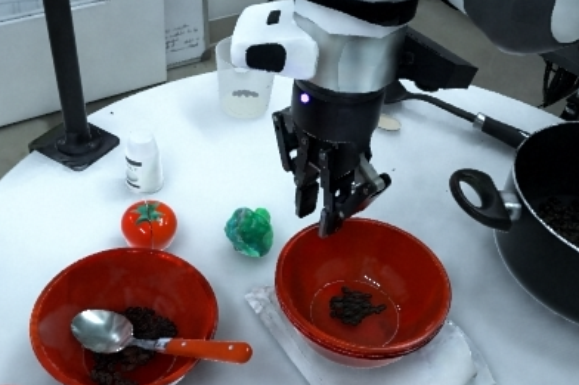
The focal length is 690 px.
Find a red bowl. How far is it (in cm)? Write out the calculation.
Position in the image: (312, 258)
Opposite edges: (276, 284), (450, 284)
Apparent span = 450 - 276 = 174 px
Actual span: about 16.1 cm
Distance = focal length * actual span / apparent span = 690 * 16.1 / 174 = 63.8 cm
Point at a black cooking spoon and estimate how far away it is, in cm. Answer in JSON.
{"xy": [507, 130], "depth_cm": 88.8}
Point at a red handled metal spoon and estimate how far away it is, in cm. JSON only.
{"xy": [107, 329], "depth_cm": 63.6}
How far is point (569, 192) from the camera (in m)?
0.835
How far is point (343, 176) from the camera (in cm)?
60.7
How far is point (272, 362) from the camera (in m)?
0.642
